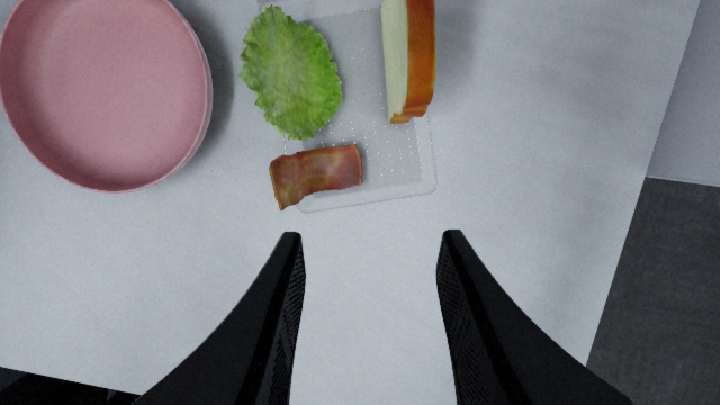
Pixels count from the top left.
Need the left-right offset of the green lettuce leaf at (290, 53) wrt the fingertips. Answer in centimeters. 6.9cm to the left.
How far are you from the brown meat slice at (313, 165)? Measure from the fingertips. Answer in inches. About 10.4in.
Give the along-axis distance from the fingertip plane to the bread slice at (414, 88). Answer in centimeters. About 15.8cm.
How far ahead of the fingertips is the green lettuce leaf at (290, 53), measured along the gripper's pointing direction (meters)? About 0.272m.
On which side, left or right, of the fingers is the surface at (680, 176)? Right.
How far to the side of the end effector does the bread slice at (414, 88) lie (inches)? 1.3in to the right.
